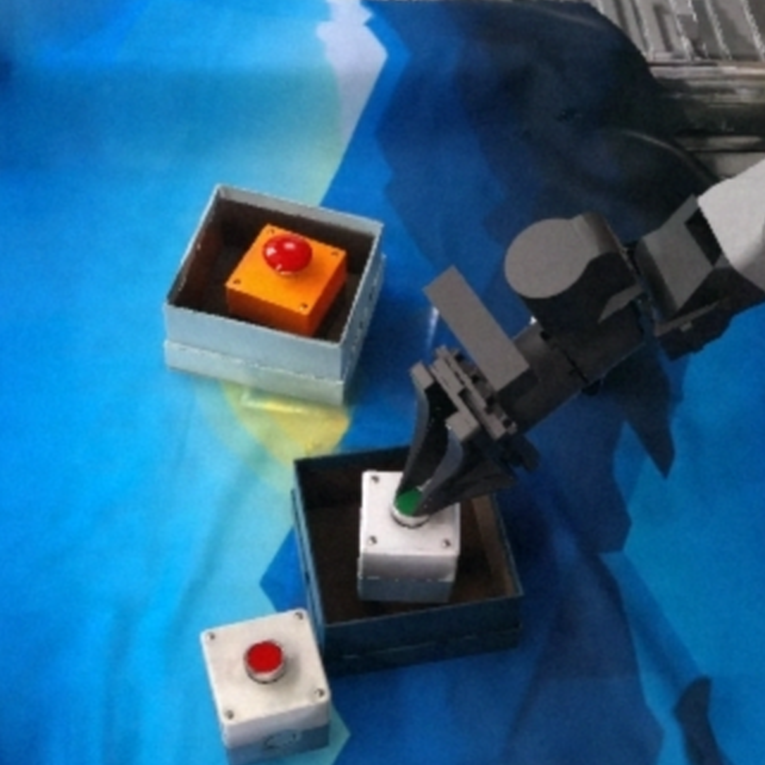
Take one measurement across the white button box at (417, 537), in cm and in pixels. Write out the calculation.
Physical span: about 7.1 cm
Edge pixels: (360, 535), (459, 539)
Apparent span = sqrt((459 - 360)^2 + (539 - 535)^2) = 99 px
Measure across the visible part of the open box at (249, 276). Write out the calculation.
Physical span: about 15.3 cm
Edge pixels: (181, 261), (366, 303)
Apparent span = sqrt((366 - 181)^2 + (303 - 261)^2) = 190 px
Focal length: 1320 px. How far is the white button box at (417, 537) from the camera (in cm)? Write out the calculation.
Distance from the camera = focal length * physical span / apparent span = 1320 * 7.1 / 99 = 94.7 cm
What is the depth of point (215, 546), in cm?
102.6
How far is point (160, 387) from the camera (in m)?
1.10
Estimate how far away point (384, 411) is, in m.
1.12
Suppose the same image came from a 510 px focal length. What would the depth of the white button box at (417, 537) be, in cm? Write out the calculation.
Distance from the camera = focal length * physical span / apparent span = 510 * 7.1 / 99 = 36.6 cm
